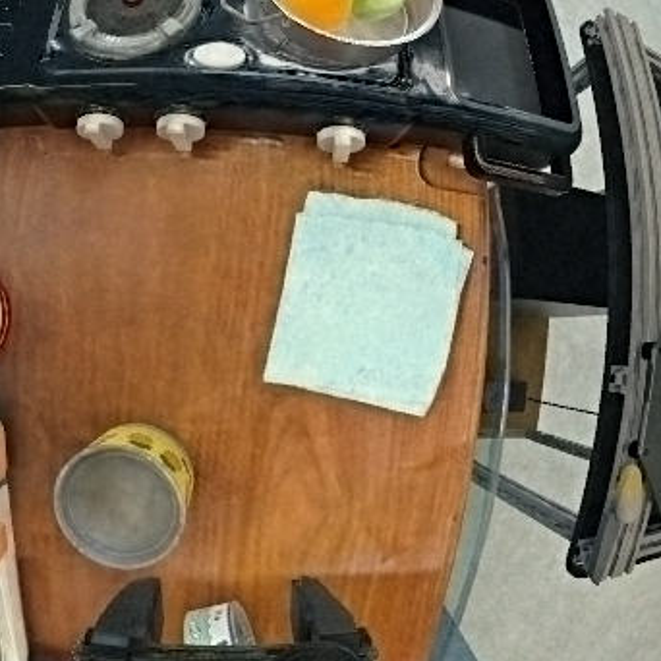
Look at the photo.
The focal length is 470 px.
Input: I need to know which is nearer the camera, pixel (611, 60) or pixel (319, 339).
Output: pixel (319, 339)
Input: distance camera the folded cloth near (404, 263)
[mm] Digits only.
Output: 278
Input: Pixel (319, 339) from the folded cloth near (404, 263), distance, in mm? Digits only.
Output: 69
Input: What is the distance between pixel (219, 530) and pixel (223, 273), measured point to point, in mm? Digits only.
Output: 155
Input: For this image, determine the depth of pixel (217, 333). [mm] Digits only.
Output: 260
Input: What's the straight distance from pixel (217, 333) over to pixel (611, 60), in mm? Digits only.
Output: 390
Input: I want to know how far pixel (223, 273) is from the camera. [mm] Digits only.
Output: 260
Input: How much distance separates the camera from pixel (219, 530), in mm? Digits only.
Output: 260
